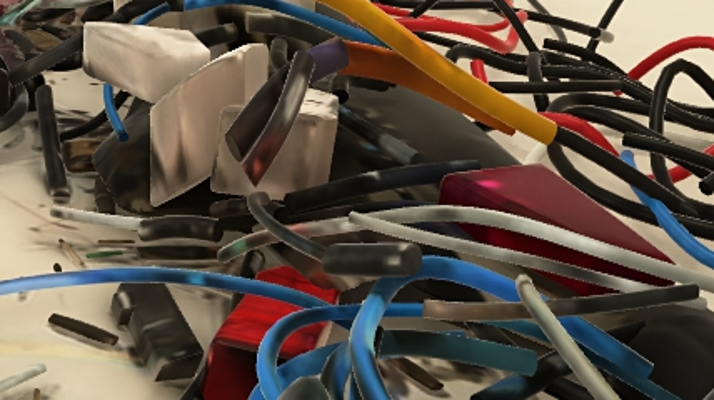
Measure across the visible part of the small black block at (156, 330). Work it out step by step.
True size ≈ 1.3 cm
Endpoints: (135, 343), (183, 315)
Apparent size = sqrt((183 - 135)^2 + (343 - 315)^2) = 56 px
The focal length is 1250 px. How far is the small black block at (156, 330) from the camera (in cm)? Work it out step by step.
Distance = focal length * true size / apparent size = 1250 * 1.3 / 56 = 29.0 cm
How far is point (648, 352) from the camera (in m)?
0.288
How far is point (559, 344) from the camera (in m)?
0.233
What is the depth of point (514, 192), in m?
0.331
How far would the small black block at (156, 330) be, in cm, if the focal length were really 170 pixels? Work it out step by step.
Distance = focal length * true size / apparent size = 170 * 1.3 / 56 = 3.9 cm
